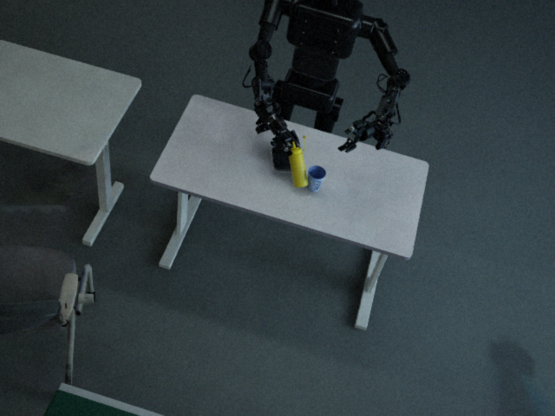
Query: Depth reading at the yellow squeeze bottle seen at x=300, y=173? (Unit: feet)
Result: The camera is 10.5 feet from the yellow squeeze bottle seen at x=300, y=173.
Query: Could you work out the distance between the yellow squeeze bottle seen at x=300, y=173 and the spot at x=355, y=326? (Unit: feet)
Result: About 3.1 feet, straight-line.
Query: Where along the depth axis is the chair seen at x=33, y=276, counting from the camera? (Unit: feet)
Result: The depth is 10.3 feet.
Query: Distance between the spot at x=485, y=393 and the chair seen at x=33, y=276 please
(Unit: feet)
Result: About 7.3 feet, straight-line.
Query: how far the spot at x=244, y=111 from the spot at x=474, y=248
(Unit: feet)
Result: Straight line: 5.3 feet.
Query: what depth is the spot at x=278, y=83 at
(Unit: feet)
Result: The spot at x=278, y=83 sits about 12.0 feet away.
